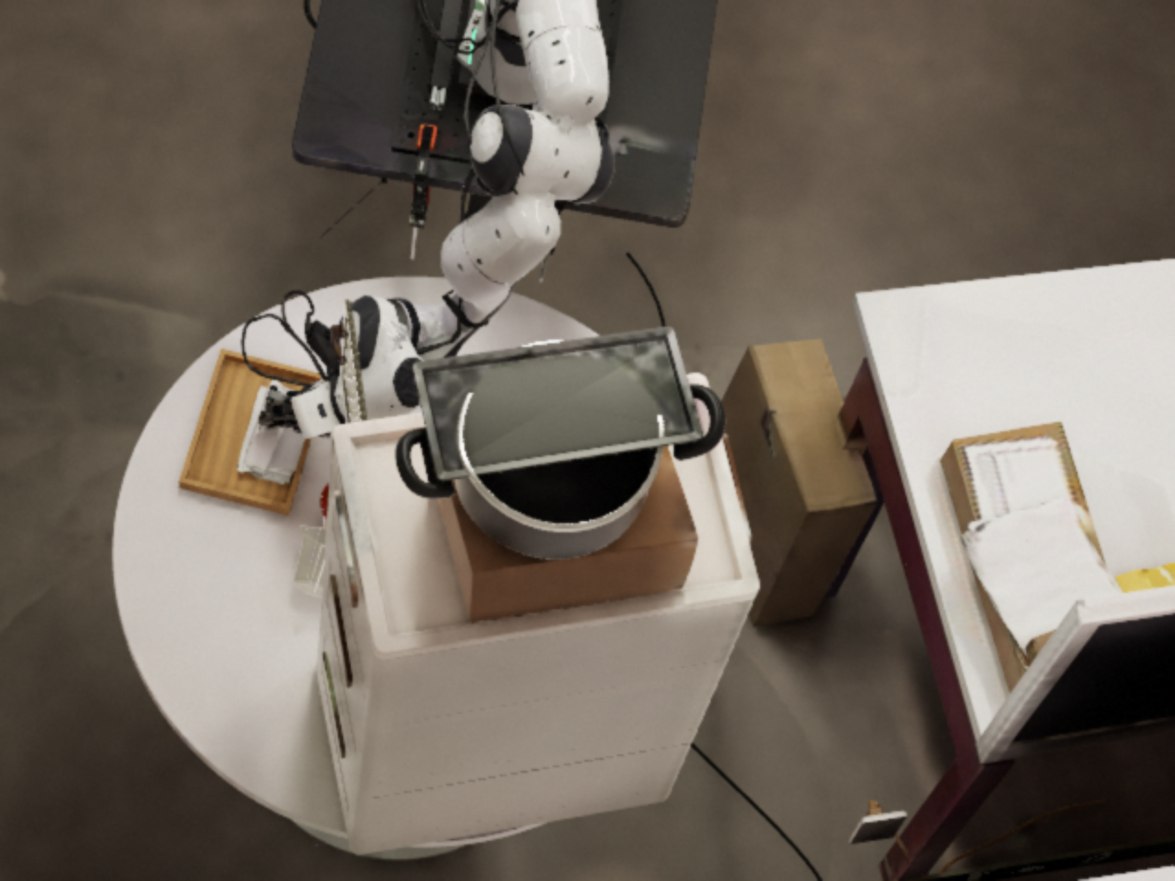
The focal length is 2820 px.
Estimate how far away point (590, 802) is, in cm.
402.2
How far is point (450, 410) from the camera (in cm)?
312.3
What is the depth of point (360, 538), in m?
3.336
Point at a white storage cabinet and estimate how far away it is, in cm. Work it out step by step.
Pixel: (626, 698)
Edge pixels: (317, 642), (678, 770)
Size in the image = √((678 - 317)² + (770 - 642)²) = 383 px
True size ≈ 53.5 cm
Distance from the camera = focal length × true size / size in the image = 2820 × 53.5 / 383 = 393.9 cm
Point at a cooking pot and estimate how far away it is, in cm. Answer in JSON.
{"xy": [555, 518], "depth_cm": 320.1}
